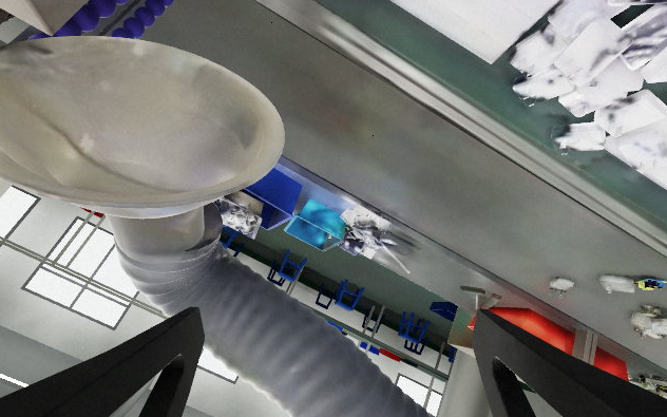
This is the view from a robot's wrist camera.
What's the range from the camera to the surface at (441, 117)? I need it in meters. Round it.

0.54

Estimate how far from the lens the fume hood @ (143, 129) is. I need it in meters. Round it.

0.27

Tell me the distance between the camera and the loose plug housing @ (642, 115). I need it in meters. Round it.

0.38

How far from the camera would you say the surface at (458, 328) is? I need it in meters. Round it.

1.87

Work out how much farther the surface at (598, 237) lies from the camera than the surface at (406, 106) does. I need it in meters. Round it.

0.09

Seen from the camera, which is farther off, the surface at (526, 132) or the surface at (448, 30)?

surface at (526, 132)

